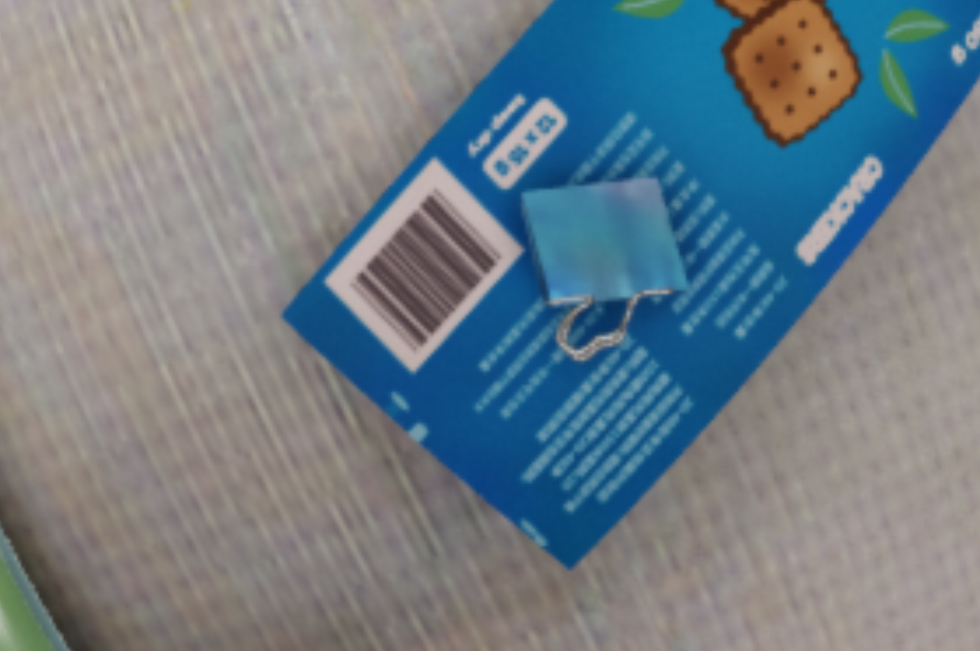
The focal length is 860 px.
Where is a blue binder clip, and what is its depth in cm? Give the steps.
Pixel: (589, 267)
Opposite edges: (585, 185), (626, 330)
Span in the image = sqrt((626 - 585)^2 + (330 - 185)^2) = 151 px
True span ≈ 3.5 cm
Distance = focal length * true span / span in the image = 860 * 3.5 / 151 = 19.9 cm
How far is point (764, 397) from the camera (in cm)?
25.4
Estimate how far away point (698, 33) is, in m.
0.199
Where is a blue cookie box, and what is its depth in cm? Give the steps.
Pixel: (687, 43)
Opposite edges: (535, 21), (830, 279)
Span in the image = sqrt((830 - 535)^2 + (279 - 21)^2) = 392 px
True span ≈ 9.6 cm
Distance = focal length * true span / span in the image = 860 * 9.6 / 392 = 21.1 cm
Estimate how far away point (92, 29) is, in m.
0.257
